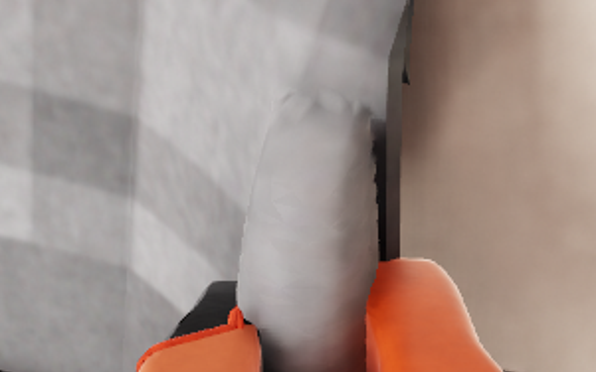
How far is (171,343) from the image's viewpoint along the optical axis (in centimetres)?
10.2

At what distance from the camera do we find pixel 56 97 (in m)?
0.146

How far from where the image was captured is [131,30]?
13.8 cm

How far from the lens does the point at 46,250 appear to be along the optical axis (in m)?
0.161

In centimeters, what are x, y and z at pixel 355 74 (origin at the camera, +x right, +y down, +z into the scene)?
(0.6, -1.1, 11.3)

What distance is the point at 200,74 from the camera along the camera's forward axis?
12.9 cm

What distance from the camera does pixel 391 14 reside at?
11.1 cm

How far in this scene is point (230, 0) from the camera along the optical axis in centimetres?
12.0

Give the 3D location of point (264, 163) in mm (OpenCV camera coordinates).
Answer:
(-3, -2, 110)

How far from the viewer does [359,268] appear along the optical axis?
109 mm

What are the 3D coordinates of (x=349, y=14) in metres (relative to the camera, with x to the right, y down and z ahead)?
(0.005, -0.017, 0.113)

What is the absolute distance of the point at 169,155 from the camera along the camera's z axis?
14.1cm

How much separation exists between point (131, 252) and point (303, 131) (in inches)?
2.16
